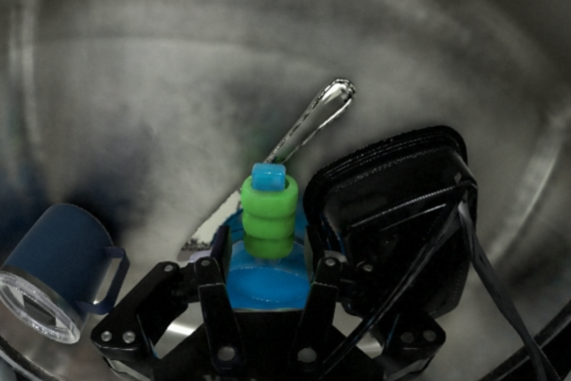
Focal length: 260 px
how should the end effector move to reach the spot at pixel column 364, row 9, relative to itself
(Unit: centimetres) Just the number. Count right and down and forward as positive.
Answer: (6.2, -15.1, 1.7)
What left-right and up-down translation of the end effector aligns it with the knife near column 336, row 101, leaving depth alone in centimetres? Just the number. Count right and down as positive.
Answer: (4.4, -8.7)
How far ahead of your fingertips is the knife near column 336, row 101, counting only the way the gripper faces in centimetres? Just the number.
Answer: 1.8
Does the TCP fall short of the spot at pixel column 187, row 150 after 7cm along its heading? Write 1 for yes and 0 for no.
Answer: 0
